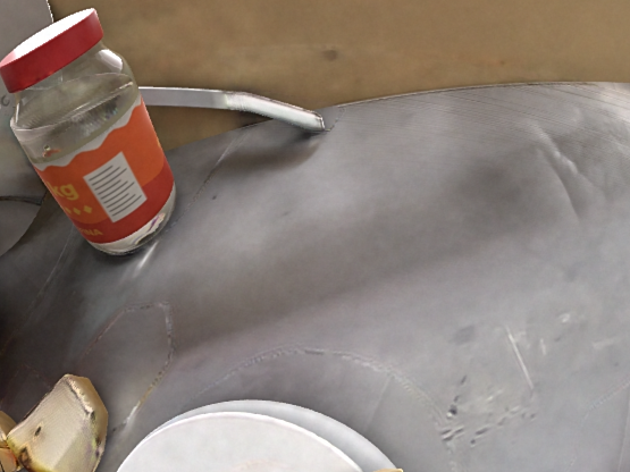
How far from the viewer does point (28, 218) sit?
28.8cm

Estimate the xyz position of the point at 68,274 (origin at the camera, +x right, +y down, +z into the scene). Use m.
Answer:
(-0.217, 0.029, 0.268)

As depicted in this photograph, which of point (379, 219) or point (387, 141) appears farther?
point (387, 141)

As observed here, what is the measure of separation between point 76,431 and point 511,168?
1.279 ft

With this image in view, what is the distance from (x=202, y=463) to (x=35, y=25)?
33.7 centimetres

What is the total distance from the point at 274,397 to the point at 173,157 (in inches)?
10.25

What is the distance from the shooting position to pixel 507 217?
0.26 m

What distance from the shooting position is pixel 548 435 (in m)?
0.16

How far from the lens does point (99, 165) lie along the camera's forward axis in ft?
0.68

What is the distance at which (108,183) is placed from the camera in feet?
0.71

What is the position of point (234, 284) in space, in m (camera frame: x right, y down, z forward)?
(-0.056, 0.033, 0.247)

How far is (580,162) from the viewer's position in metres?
0.30

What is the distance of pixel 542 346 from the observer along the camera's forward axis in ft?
0.64

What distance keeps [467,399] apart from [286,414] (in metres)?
0.10

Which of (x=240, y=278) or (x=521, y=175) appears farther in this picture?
(x=521, y=175)

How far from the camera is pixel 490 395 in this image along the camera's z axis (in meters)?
0.18

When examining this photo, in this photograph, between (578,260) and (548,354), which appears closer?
(548,354)
